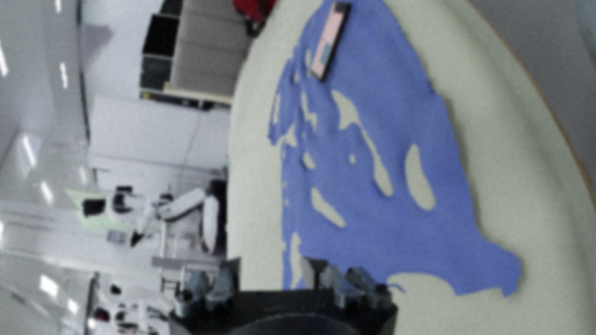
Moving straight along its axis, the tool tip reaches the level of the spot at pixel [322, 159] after 304 mm.
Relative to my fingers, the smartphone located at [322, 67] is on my right.
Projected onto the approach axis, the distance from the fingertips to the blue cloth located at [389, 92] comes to 148 mm.
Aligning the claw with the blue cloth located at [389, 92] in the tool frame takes 162 mm to the right and 171 mm up.
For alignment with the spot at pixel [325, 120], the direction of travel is right.
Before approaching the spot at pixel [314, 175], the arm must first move 98 mm to the right and 57 mm up.
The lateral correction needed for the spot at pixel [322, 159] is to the right.
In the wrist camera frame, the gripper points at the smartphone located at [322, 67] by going up.
